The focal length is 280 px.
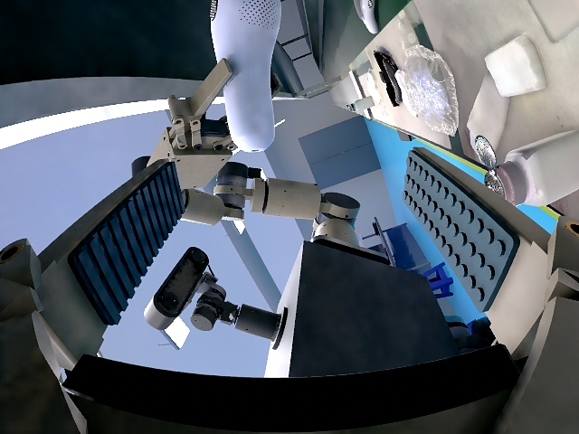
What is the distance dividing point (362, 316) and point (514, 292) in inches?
13.82

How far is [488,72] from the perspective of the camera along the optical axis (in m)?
0.281

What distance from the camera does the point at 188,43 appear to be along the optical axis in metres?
0.556

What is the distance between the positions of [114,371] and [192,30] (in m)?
0.815

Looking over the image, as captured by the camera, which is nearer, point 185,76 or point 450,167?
point 450,167

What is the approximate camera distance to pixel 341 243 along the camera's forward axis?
1.734 ft

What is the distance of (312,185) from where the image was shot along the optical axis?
2.320 feet

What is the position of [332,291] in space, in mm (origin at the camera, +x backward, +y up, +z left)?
(-393, -109, -63)

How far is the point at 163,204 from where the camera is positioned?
3.05 inches

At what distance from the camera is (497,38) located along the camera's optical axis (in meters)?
0.235

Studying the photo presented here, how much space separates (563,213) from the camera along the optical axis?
23.1 cm

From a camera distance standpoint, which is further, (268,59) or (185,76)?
(185,76)

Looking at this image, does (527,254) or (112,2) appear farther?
(112,2)

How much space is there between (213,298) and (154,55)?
1.417 feet

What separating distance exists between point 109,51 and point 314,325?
1.524 ft

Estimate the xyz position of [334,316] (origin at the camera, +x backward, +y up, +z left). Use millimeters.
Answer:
(-346, -131, -59)

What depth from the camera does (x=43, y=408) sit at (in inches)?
0.50
